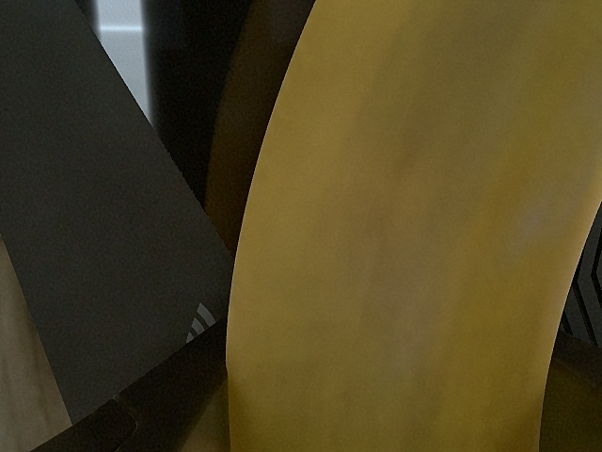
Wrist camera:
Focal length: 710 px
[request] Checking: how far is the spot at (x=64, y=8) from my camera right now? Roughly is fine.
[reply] Around 4 inches.
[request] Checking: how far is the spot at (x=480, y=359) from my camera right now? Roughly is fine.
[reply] Around 3 inches.
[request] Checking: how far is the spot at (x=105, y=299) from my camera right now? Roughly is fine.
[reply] Around 4 inches.
